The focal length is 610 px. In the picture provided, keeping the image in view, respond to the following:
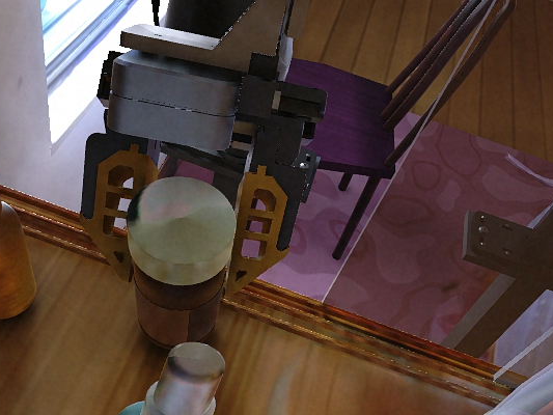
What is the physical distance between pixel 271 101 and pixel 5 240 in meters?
0.142

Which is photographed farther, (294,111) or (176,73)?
(294,111)

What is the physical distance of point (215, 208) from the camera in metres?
0.247

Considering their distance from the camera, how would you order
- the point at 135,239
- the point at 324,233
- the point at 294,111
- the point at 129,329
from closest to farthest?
the point at 135,239 < the point at 294,111 < the point at 129,329 < the point at 324,233

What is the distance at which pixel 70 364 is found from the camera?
30.0 cm

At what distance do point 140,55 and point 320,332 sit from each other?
7.74 inches

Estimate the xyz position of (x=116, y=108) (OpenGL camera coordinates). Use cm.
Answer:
(-5.2, 3.2, -19.7)

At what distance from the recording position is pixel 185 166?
207.5 centimetres

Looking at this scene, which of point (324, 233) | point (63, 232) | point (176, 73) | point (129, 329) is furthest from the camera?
point (324, 233)

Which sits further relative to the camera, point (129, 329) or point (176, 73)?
point (129, 329)

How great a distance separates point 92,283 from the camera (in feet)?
1.090

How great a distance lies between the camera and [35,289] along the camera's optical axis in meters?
0.317

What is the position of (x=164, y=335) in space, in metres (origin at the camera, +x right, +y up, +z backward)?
(-0.055, -0.063, -0.297)

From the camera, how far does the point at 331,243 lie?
1994 millimetres

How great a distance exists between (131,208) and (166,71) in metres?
0.067

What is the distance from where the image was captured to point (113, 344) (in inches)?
12.29

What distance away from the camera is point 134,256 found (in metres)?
0.242

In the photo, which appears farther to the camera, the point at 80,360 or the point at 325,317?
the point at 325,317

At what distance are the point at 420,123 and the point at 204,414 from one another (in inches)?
55.10

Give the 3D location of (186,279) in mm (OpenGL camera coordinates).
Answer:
(-36, -28, -240)

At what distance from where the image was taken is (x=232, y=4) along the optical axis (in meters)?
0.268

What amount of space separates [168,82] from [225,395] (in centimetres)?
17.7

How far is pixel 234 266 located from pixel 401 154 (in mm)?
1361
